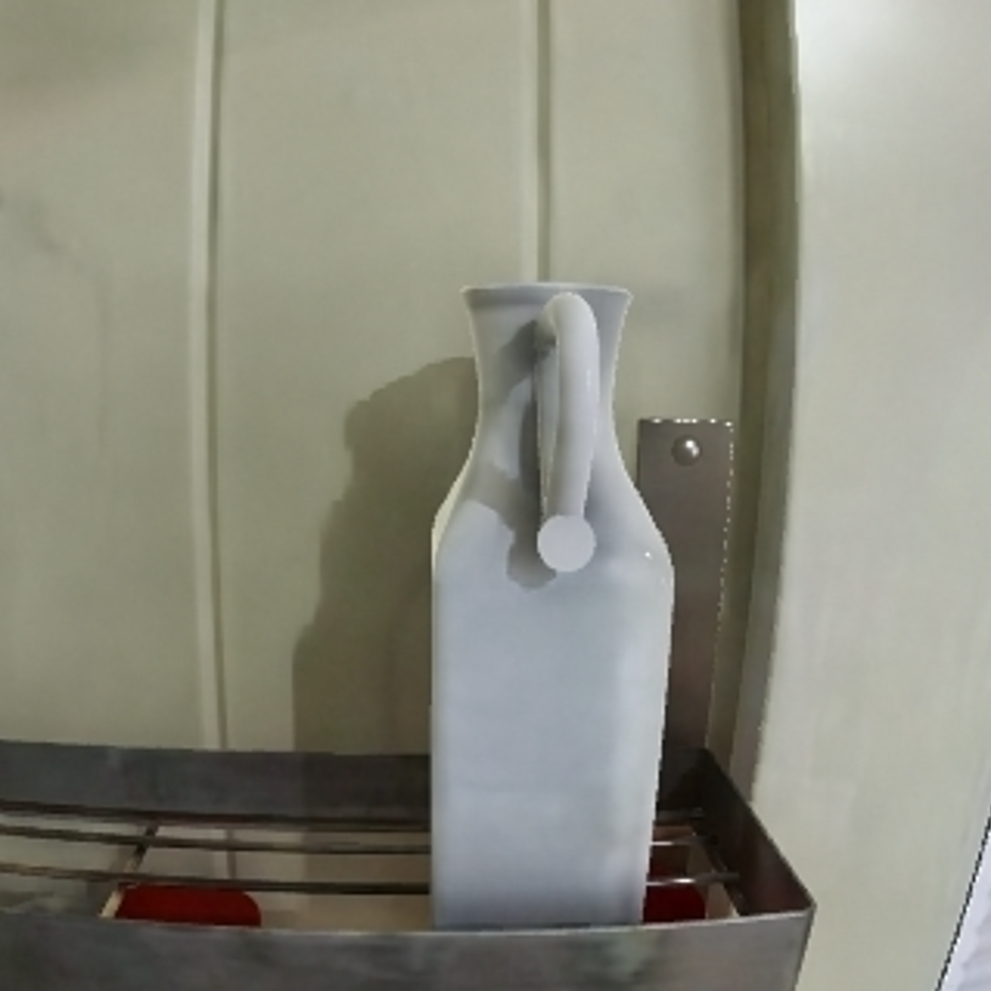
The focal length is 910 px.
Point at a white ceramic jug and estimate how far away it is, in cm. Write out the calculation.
Position in the image: (520, 790)
Endpoints: (432, 607), (670, 607)
Size in pixels = 670 − 432 = 238 px
Real size ≈ 4.4 cm
Depth = focal length × real size ÷ size in pixels = 910 × 4.4 ÷ 238 = 16.8 cm
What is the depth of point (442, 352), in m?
0.23
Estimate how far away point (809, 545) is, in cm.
21.6
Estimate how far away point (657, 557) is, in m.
0.16
